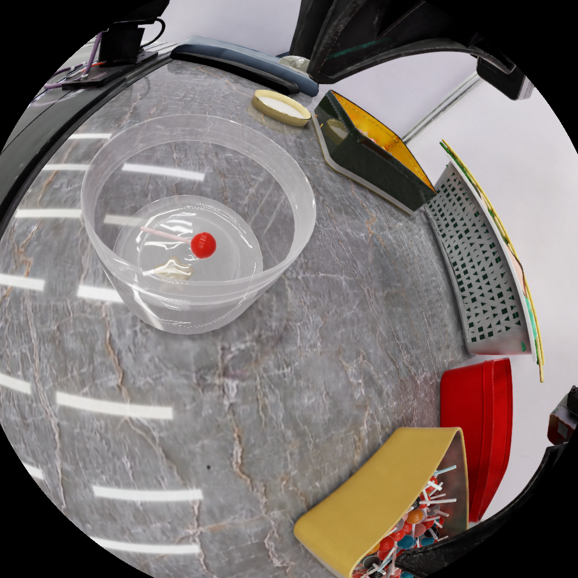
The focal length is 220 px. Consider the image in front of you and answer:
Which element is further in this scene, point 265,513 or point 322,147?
point 322,147

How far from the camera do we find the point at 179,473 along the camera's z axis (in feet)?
0.217

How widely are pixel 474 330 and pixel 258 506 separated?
1.010ft

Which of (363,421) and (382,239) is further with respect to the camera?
(382,239)

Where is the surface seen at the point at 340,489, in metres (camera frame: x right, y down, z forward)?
(0.031, 0.120, 0.090)

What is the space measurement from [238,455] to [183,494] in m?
0.036

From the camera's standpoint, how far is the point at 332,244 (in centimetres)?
16.6

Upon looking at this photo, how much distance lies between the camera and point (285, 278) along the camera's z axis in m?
0.134

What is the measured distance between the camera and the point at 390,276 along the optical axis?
0.191 m

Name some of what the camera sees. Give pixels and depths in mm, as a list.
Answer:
- lollipop (205,250): 99 mm
- grey laundry basket (512,341): 157 mm
- clear round container (113,184): 63 mm

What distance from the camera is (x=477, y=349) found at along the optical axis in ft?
0.689

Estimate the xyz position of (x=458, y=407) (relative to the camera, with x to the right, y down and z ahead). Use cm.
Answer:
(16.3, 11.4, 14.6)

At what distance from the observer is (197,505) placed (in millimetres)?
62

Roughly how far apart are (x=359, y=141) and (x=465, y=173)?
0.786ft

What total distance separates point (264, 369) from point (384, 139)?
1.415 feet

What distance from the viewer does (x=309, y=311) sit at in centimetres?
13.3

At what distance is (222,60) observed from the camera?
0.224 meters

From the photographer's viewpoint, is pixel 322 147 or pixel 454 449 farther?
pixel 322 147
